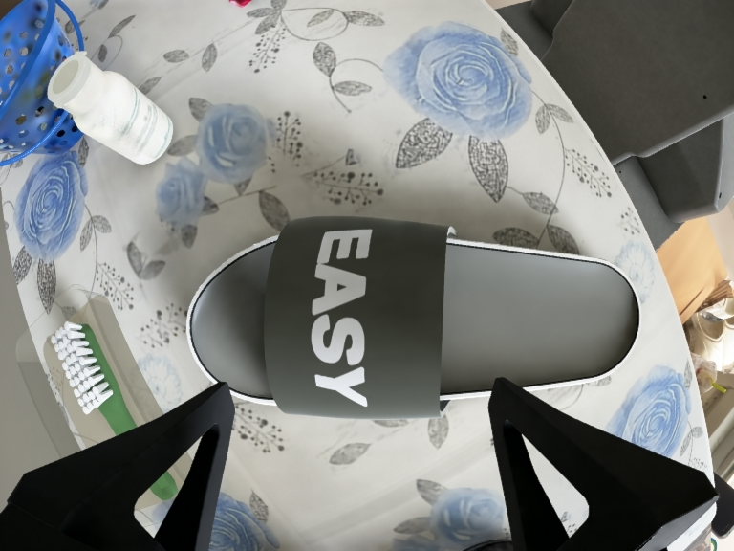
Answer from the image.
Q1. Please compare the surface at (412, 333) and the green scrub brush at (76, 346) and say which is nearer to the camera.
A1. the surface at (412, 333)

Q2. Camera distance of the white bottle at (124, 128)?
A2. roughly 171 millimeters

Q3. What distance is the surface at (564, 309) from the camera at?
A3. roughly 195 millimeters

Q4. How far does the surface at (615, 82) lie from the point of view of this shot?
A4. roughly 274 millimeters

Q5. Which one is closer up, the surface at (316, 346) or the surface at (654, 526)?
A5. the surface at (654, 526)

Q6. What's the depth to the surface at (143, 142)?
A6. roughly 194 millimeters

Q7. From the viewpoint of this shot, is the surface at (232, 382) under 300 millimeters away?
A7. yes

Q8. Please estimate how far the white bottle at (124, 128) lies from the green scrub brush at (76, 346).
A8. roughly 153 millimeters

